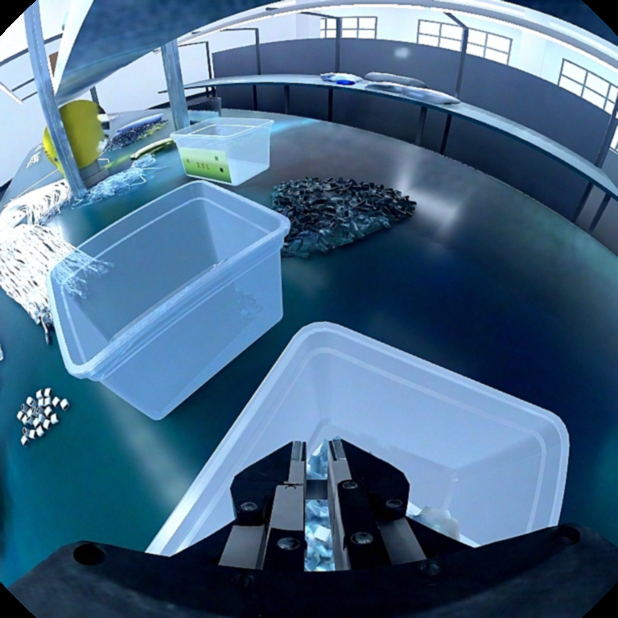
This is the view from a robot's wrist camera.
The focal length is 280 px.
Of the clear box near (x=208, y=156) and the spot at (x=126, y=456), the camera is farther from the clear box near (x=208, y=156).
How much farther the spot at (x=323, y=162) is than the clear bin near (x=183, y=327) from the camera: 416 mm.
The estimated depth of the spot at (x=216, y=183) from the camera is 547 mm.
The image puts the spot at (x=54, y=178) at a depth of 812 mm.
